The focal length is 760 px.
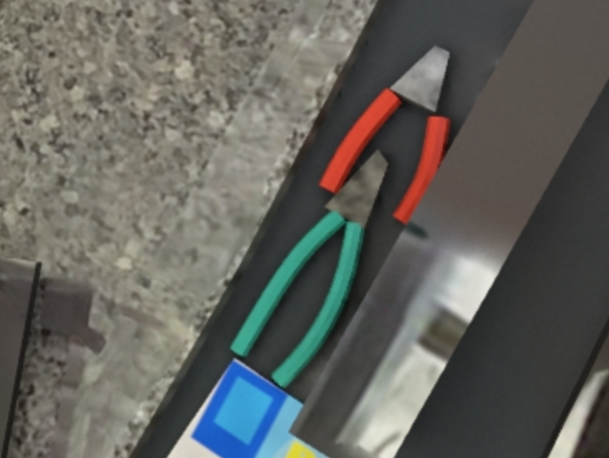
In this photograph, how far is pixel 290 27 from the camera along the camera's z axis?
1.696 ft

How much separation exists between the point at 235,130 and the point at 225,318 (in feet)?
0.428

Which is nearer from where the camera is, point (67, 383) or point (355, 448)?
point (355, 448)

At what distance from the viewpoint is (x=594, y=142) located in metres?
0.496

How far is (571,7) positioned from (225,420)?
342mm

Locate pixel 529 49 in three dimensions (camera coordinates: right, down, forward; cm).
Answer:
(12.1, -9.7, 40.1)

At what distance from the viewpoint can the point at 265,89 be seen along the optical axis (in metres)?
0.517

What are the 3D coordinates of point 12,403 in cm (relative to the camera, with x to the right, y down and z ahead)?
(-19.8, 11.9, 52.6)

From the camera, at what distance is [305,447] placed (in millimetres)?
512

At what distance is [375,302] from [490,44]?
218 mm

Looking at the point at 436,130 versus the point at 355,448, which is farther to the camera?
the point at 436,130

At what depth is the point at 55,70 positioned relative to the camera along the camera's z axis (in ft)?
1.791

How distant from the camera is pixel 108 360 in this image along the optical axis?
0.522 metres

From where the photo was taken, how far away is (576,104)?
15.52 inches

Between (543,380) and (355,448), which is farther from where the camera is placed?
(543,380)

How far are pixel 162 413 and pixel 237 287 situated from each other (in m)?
0.102

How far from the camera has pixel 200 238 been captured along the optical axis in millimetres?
517
